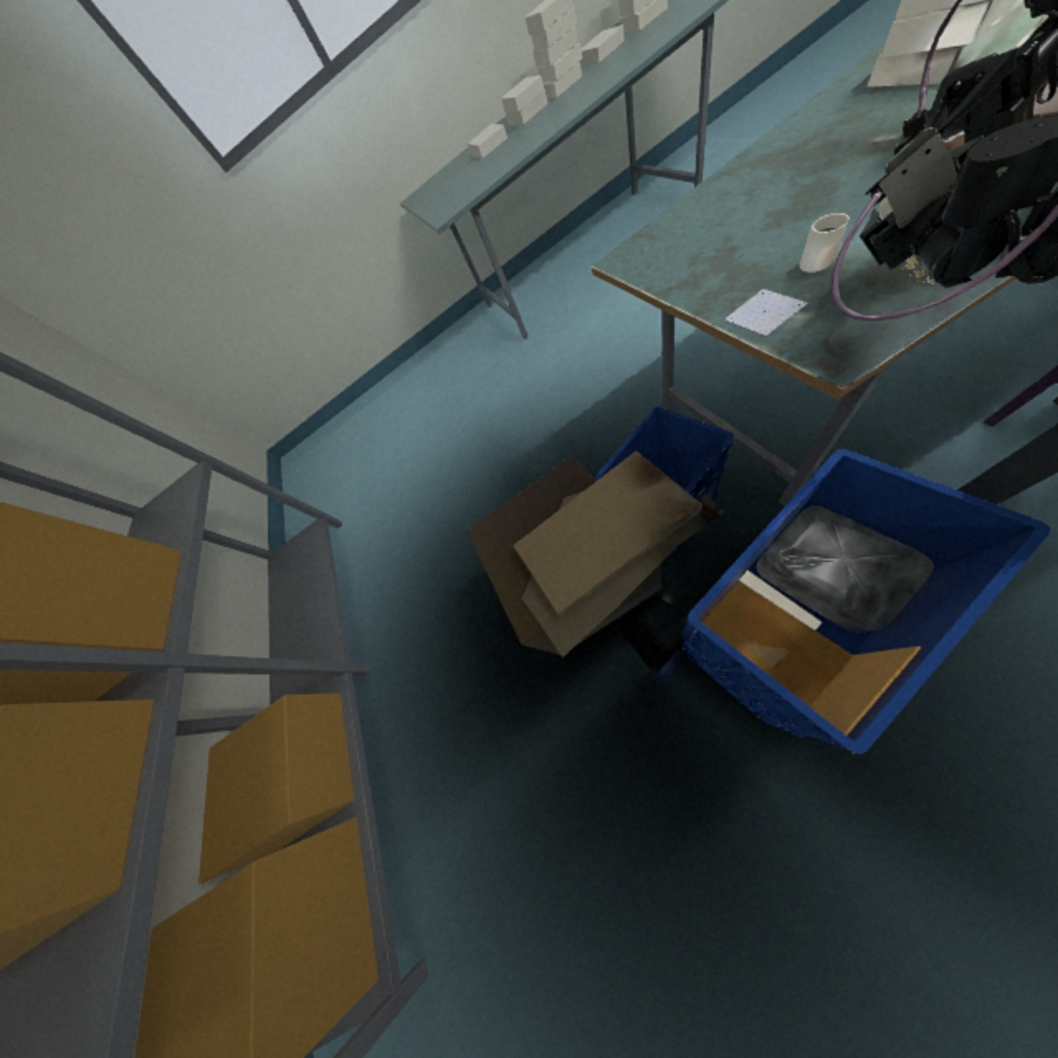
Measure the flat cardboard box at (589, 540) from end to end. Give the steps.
Real size ≈ 47.9 cm
Edges: (535, 581), (671, 479)
Apparent size = √((671 - 535)² + (581 - 479)²) = 170 px
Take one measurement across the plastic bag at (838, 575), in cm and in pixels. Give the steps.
Real size ≈ 22.2 cm
Edges: (816, 611), (869, 528)
Apparent size = √((869 - 816)² + (611 - 528)²) = 98 px
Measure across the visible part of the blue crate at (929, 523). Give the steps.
Real size ≈ 53.1 cm
Edges: (760, 703), (943, 485)
Apparent size = √((943 - 760)² + (703 - 485)²) = 285 px
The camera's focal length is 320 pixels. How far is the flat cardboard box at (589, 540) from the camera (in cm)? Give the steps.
Distance from the camera = focal length × real size / apparent size = 320 × 47.9 / 170 = 90.2 cm
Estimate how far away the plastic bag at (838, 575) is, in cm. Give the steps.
Distance from the camera = focal length × real size / apparent size = 320 × 22.2 / 98 = 72.5 cm
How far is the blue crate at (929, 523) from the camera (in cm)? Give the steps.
Distance from the camera = focal length × real size / apparent size = 320 × 53.1 / 285 = 59.6 cm
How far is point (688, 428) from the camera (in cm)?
107.3
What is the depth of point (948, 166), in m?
0.389
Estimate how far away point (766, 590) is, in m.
0.812
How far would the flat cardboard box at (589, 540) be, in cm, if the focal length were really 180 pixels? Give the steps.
Distance from the camera = focal length × real size / apparent size = 180 × 47.9 / 170 = 50.7 cm
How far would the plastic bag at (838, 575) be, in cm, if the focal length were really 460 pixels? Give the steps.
Distance from the camera = focal length × real size / apparent size = 460 × 22.2 / 98 = 104.2 cm
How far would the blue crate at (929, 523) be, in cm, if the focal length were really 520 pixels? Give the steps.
Distance from the camera = focal length × real size / apparent size = 520 × 53.1 / 285 = 96.9 cm
